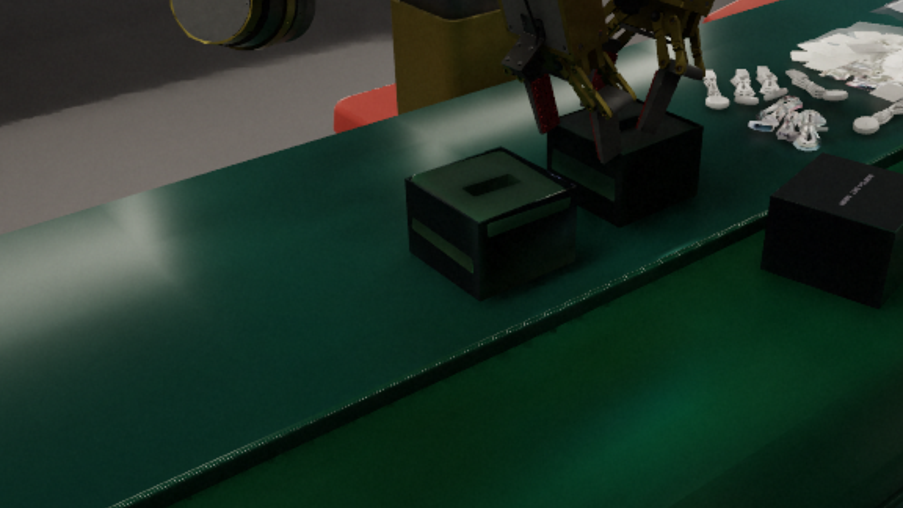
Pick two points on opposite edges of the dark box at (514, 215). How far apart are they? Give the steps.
Real size ≈ 16.0 cm
Edges: (409, 251), (576, 194)
Size in the image = √((576 − 409)² + (251 − 194)²) = 176 px
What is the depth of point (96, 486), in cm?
67.8
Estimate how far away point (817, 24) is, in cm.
146.5
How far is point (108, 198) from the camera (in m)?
2.64
